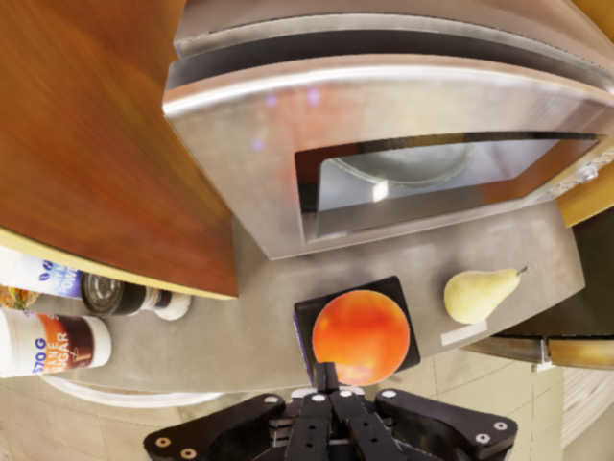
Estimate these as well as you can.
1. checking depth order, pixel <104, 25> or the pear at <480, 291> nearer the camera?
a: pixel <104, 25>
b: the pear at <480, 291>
a
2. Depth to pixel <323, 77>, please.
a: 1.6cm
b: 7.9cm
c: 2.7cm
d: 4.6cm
b
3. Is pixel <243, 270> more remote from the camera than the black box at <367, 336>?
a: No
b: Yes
b
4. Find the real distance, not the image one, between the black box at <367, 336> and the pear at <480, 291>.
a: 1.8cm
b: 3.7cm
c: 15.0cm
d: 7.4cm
c
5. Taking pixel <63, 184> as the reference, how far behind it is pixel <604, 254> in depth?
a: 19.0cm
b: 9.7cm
a
